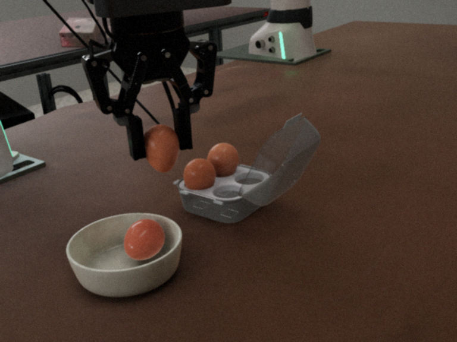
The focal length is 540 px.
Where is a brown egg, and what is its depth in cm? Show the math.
Pixel: (155, 140)
Endpoints: (159, 124), (165, 172)
Span in pixels = √((165 - 159)² + (172 - 124)²) = 48 px
True span ≈ 5.3 cm
Distance = focal length · true span / span in pixels = 540 · 5.3 / 48 = 59.6 cm
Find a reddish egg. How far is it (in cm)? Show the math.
Pixel: (152, 240)
Endpoints: (124, 239), (164, 239)
Span in pixels = 164 - 124 = 40 px
True span ≈ 4.4 cm
Distance = focal length · true span / span in pixels = 540 · 4.4 / 40 = 59.4 cm
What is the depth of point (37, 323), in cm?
50.4
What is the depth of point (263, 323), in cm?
48.6
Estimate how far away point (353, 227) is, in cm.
63.5
